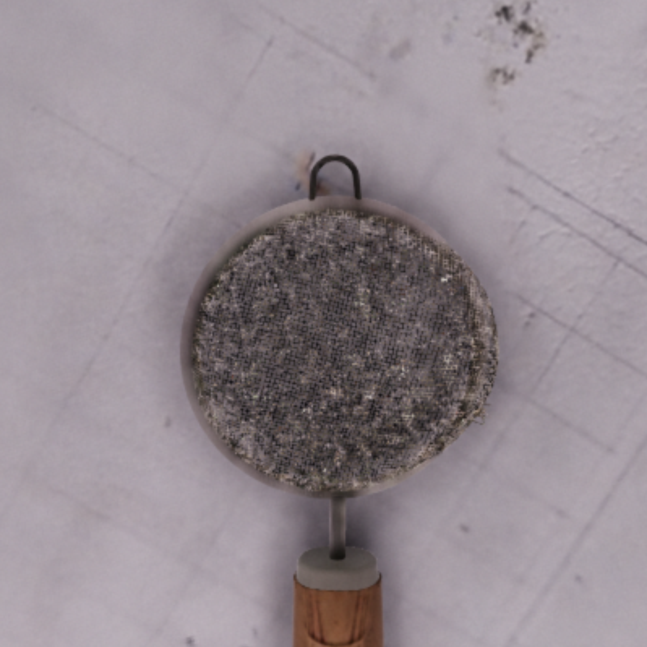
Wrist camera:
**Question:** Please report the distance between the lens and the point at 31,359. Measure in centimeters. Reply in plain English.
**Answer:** 22.5 centimeters, roughly.

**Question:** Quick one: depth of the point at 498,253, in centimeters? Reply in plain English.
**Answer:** 21.9 centimeters from the camera.

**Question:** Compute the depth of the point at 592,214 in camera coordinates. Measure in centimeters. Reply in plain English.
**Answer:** Depth: 21.8 centimeters.

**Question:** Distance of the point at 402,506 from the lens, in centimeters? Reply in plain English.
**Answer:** 23.1 centimeters.

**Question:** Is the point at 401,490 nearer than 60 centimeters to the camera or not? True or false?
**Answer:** True.

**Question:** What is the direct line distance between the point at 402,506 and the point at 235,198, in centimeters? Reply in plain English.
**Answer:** I'd say 8.4 centimeters.

